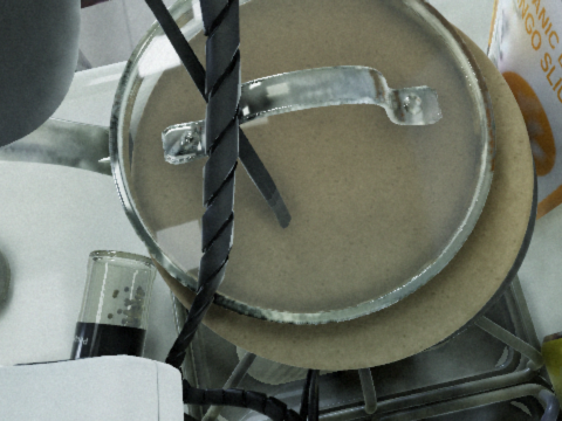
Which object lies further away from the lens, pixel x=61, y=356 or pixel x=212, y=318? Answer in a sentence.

Depth comparison of pixel x=61, y=356 and pixel x=212, y=318: the farther is pixel x=61, y=356.

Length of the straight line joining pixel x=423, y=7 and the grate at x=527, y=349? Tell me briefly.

Straight-line distance, pixel x=423, y=7 to the grate at x=527, y=349: 19.7 cm.

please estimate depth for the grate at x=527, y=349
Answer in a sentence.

The grate at x=527, y=349 is at a depth of 33.5 cm.

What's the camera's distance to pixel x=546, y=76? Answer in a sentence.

The depth of pixel x=546, y=76 is 28.8 cm.

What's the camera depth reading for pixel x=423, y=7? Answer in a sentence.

The distance from the camera to pixel x=423, y=7 is 27.1 cm.

